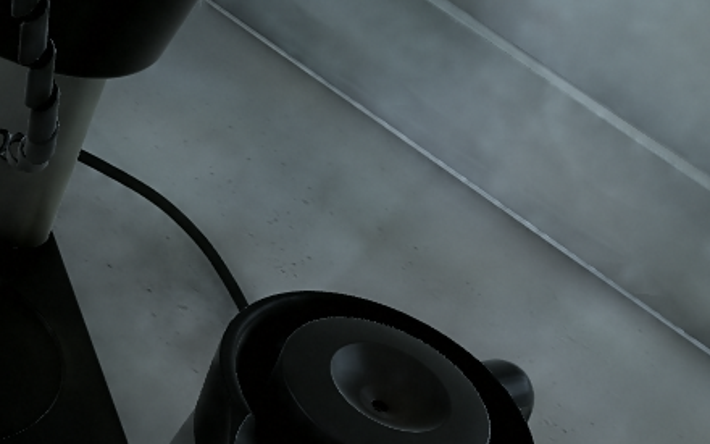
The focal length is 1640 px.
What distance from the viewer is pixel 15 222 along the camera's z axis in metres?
0.836

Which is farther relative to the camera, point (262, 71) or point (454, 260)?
point (262, 71)

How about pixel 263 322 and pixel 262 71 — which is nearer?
pixel 263 322

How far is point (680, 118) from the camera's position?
1.119 m

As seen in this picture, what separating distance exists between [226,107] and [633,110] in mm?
283

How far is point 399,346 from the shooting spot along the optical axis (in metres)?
0.653

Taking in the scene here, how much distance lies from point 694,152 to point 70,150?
0.479 meters

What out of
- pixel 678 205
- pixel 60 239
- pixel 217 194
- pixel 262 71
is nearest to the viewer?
pixel 60 239

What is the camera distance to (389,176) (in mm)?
1155

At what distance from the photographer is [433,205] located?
1146 mm

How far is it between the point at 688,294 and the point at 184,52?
0.397 meters

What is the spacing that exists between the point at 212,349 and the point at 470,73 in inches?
13.78

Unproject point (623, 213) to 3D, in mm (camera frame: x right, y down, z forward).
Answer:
(187, -6, 1136)

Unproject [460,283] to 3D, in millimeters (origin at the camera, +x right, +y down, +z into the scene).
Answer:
(69, 40, 1075)

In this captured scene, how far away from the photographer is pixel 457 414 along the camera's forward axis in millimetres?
631

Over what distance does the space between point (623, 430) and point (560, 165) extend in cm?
22.1

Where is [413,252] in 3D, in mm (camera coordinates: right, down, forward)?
(39, 20, 1084)

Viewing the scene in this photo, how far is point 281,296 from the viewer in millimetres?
663

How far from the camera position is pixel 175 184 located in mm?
1036

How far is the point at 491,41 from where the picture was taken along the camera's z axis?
3.789ft

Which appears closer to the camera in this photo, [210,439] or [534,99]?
[210,439]

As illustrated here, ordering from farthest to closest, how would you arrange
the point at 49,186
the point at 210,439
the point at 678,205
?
the point at 678,205 > the point at 49,186 > the point at 210,439

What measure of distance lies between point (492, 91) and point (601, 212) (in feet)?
0.378
